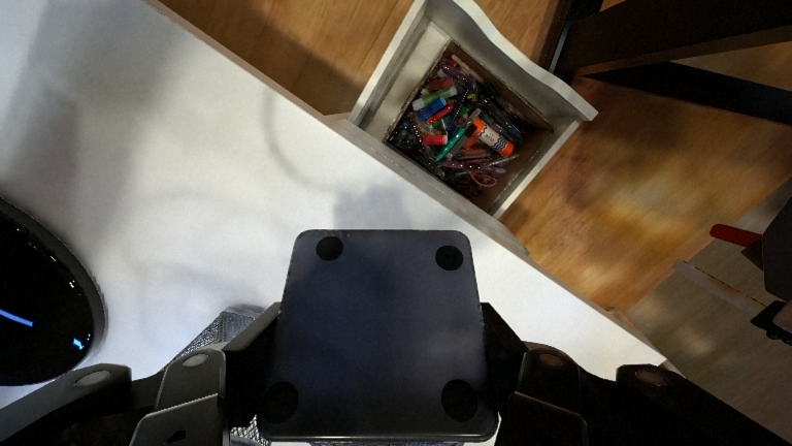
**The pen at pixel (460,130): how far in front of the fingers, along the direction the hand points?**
The pen at pixel (460,130): 0.388 metres.

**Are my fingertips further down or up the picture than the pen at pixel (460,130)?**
In the picture, the fingertips appear further down.

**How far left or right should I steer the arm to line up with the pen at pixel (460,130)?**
From here, 0.119 metres right.

